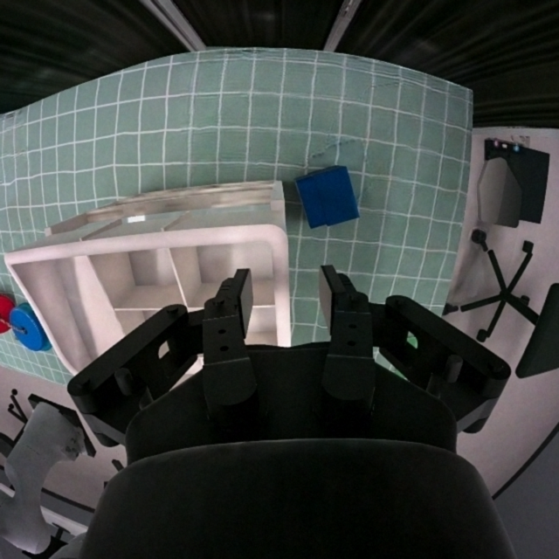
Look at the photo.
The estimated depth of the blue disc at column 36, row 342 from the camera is 17.6 inches.
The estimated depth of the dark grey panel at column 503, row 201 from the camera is 40.6 inches.
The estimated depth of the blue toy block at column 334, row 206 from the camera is 12.5 inches.
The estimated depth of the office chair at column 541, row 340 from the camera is 31.2 inches.
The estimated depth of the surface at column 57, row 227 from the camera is 8.1 inches.
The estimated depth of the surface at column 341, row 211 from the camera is 12.6 inches.
